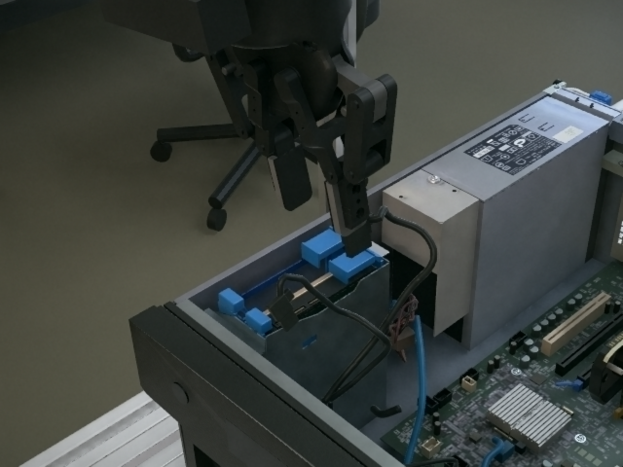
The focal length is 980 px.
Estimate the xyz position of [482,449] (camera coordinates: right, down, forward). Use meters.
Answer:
(0.129, 0.164, 0.744)

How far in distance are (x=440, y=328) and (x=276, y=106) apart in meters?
0.318

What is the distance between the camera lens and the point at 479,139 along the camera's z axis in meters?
0.822

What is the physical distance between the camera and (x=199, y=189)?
2.546 metres

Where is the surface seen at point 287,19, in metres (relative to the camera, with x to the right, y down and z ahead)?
(-0.012, -0.104, 0.480)

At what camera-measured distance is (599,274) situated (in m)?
0.908

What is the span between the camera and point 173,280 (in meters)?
2.248

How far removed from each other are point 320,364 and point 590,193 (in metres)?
0.326

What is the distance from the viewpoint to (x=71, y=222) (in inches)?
96.16

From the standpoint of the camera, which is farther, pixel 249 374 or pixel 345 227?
pixel 249 374

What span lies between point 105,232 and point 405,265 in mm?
1713

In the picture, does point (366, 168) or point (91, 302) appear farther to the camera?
point (91, 302)

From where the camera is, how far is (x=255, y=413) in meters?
0.576

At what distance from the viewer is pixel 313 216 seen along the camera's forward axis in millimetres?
2435

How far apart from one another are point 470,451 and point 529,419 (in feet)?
0.171

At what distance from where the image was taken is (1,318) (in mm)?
2158

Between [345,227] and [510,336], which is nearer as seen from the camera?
[345,227]
